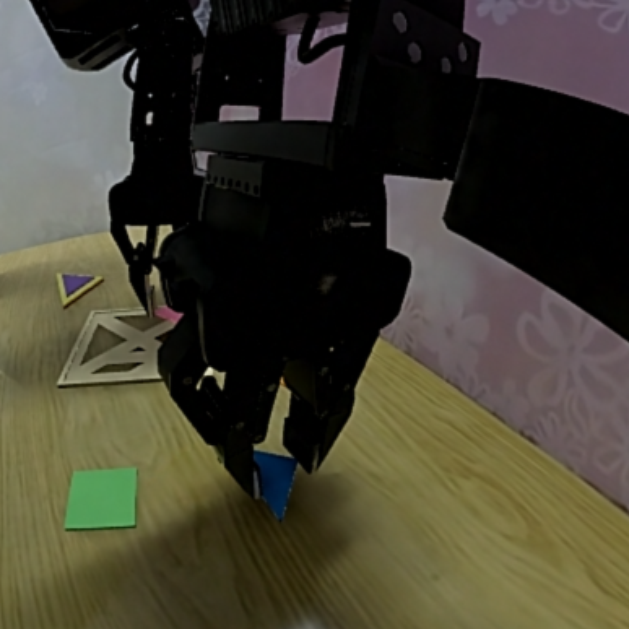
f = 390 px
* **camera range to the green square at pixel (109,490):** 0.191 metres.
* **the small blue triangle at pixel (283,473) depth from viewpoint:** 0.194 metres.
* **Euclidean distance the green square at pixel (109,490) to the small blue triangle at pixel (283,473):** 0.105 metres.
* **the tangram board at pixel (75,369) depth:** 0.288 metres.
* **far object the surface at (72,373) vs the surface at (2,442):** The surface at (72,373).
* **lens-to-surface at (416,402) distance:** 0.297 metres.
